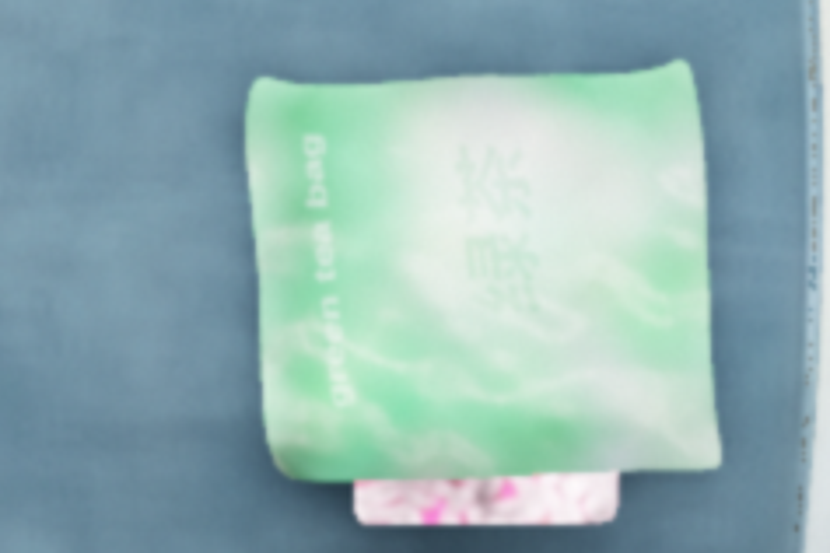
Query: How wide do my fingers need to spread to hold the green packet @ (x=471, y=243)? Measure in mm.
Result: 94 millimetres.
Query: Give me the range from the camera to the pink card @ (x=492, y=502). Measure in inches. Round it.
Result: 8 inches.
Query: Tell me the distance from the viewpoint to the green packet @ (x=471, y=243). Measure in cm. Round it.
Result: 19 centimetres.
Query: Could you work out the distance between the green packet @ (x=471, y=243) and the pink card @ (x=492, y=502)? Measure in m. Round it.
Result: 0.06 metres.
